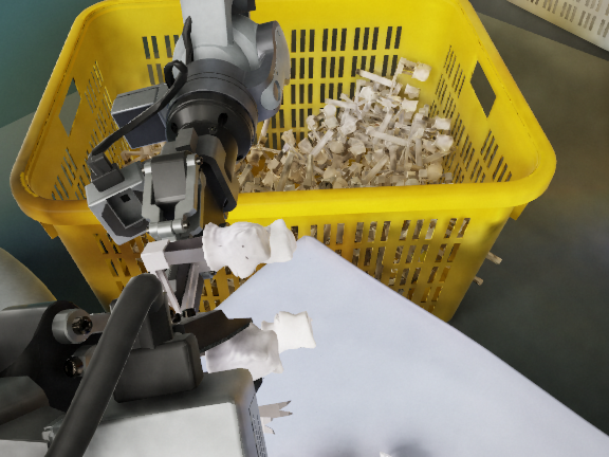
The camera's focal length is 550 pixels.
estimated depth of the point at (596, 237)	119cm
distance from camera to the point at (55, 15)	184cm
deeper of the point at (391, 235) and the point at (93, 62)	The point at (93, 62)
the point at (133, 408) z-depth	12cm
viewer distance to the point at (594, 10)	164cm
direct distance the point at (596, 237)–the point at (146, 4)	104cm
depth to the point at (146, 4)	106cm
